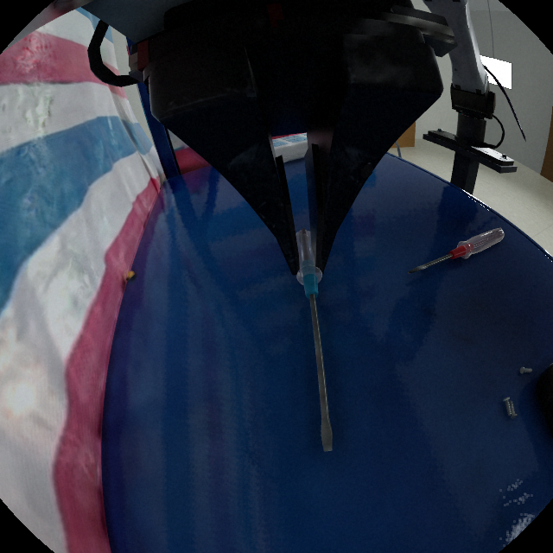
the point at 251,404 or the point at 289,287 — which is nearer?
the point at 251,404

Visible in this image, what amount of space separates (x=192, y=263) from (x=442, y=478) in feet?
0.732

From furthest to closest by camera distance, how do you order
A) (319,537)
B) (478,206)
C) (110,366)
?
(478,206) → (110,366) → (319,537)

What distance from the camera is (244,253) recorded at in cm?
19.8

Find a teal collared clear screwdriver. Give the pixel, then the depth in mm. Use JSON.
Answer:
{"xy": [306, 279], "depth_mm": 128}

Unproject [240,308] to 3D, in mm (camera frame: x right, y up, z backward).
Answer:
(-23, -20, -156)

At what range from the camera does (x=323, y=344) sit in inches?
5.04

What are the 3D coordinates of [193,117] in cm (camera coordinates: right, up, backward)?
(-1.6, 3.1, -3.9)

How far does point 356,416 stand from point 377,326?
0.054 m

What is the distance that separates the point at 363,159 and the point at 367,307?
9.7 cm

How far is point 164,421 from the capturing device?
105 millimetres

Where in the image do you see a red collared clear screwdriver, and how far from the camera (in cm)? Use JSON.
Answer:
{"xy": [474, 244], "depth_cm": 14.9}

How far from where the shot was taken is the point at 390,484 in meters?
0.069

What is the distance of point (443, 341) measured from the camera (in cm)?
11.3

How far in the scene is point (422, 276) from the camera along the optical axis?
15.0 cm

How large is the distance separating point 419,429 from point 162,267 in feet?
0.730

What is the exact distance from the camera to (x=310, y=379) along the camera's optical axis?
0.375 ft

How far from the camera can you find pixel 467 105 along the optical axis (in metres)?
0.267

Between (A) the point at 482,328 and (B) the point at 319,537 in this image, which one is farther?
(A) the point at 482,328
